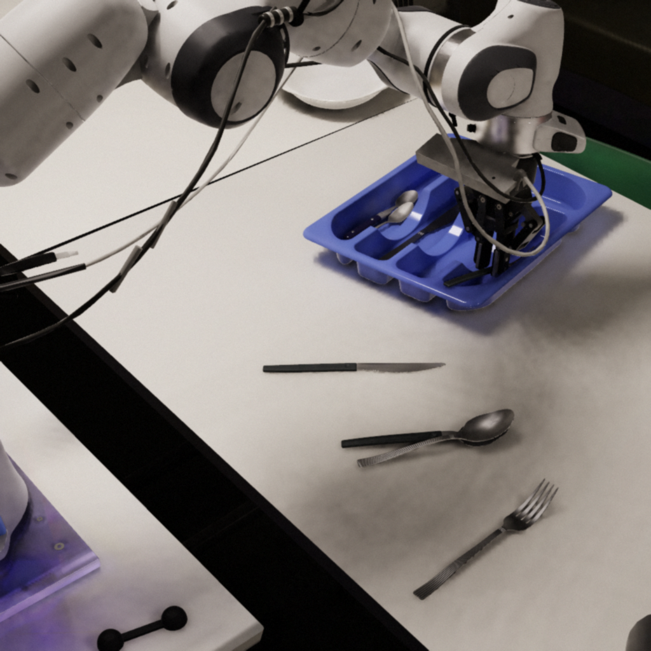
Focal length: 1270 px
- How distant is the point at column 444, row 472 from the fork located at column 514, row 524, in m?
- 0.1 meters
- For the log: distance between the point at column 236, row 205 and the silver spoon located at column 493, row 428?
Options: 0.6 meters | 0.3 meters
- 0.6 meters
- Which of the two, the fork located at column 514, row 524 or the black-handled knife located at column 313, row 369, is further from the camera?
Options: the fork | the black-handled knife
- the black-handled knife
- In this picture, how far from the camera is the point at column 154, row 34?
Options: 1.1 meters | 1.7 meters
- 1.1 meters
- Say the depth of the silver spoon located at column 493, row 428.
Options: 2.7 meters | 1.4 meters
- 1.4 meters
